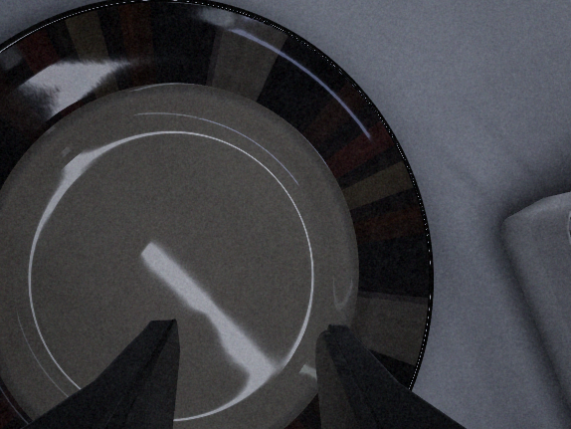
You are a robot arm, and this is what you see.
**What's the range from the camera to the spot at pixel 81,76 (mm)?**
275 mm

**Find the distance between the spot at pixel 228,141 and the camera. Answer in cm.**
31.0 cm

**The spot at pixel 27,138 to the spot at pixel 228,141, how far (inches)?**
3.3 in

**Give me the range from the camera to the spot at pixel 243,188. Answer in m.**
0.311 m

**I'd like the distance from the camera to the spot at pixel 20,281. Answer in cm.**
27.3 cm

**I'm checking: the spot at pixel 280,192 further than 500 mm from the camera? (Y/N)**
N

